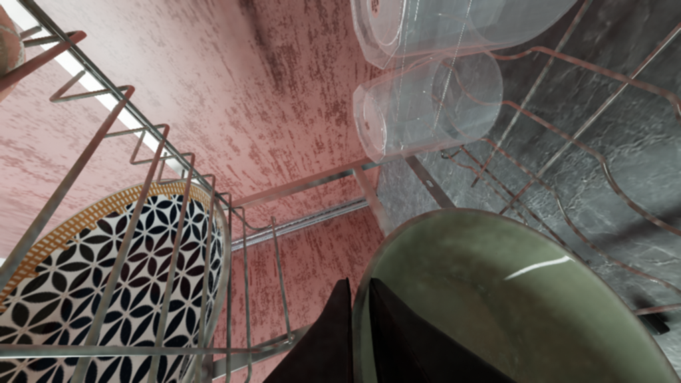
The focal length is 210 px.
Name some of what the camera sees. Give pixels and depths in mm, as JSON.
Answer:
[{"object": "clear glass cup", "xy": [382, 120], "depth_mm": 143}, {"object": "silver dish rack", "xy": [112, 96], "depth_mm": 153}]

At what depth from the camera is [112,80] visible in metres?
0.277

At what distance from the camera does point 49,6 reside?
21.4cm

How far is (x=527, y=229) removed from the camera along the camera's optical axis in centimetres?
9.7

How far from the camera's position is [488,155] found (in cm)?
24.2

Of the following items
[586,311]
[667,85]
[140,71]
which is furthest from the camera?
[140,71]

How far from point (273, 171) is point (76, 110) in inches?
12.64

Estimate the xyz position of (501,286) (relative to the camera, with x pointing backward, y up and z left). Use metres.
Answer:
(-0.118, -0.054, -0.092)

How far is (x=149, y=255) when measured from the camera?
7.00 inches

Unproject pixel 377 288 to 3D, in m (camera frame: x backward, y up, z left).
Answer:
(-0.072, -0.034, -0.013)

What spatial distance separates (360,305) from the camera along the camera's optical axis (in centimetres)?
7.4

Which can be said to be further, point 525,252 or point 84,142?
point 84,142

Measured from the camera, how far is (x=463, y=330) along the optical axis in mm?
119

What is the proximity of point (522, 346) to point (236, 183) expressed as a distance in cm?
55.8

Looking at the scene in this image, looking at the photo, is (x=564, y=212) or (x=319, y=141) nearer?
(x=564, y=212)

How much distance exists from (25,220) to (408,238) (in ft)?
2.393

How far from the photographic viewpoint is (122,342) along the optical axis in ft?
0.462
